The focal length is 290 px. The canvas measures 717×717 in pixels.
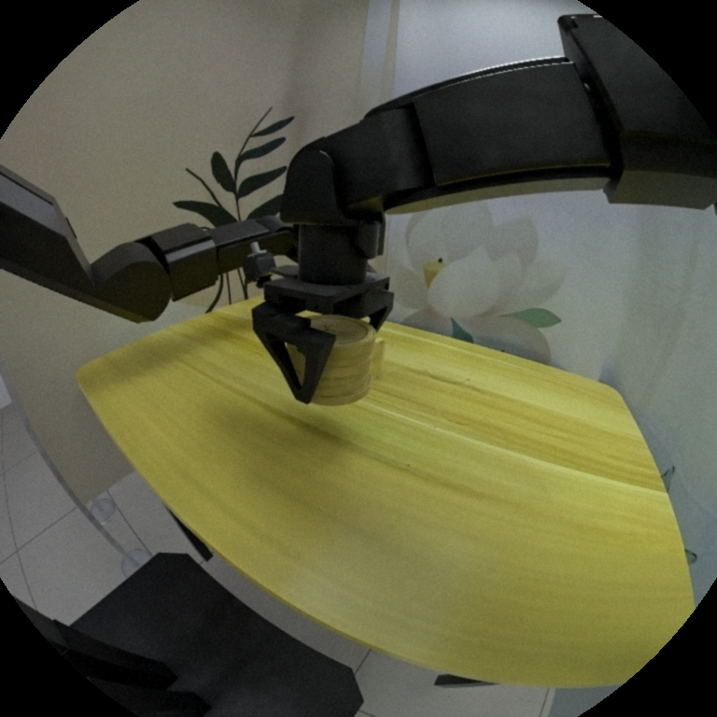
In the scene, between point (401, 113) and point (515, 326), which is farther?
point (515, 326)

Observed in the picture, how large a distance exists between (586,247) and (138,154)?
0.910 meters

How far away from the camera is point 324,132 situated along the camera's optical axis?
0.555m

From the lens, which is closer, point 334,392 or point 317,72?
point 334,392

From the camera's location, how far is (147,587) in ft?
1.340

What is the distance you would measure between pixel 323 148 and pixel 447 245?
0.456 m

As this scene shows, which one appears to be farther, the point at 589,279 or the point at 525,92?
the point at 589,279

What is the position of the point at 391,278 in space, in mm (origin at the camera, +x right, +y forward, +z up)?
(76, 641, 182)

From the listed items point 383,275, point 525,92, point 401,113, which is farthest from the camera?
point 383,275

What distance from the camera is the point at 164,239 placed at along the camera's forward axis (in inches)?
12.93

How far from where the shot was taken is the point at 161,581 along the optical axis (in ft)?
1.437

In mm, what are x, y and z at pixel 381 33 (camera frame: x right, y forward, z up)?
(53, 362, 759)

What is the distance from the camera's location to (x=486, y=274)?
1.778ft

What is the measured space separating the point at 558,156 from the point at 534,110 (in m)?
0.028

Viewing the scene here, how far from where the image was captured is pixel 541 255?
471 millimetres

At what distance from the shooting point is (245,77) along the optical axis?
45.3 centimetres

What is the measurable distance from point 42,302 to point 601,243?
1.061m

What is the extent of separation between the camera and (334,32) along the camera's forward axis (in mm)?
409

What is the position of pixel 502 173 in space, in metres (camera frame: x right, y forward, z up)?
(0.076, 0.118, 0.098)

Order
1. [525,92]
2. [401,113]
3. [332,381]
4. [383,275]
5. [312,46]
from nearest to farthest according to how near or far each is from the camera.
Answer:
[525,92] → [401,113] → [332,381] → [383,275] → [312,46]

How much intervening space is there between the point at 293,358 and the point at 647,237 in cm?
68.9

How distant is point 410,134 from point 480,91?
0.175ft

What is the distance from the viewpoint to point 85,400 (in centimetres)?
40.9
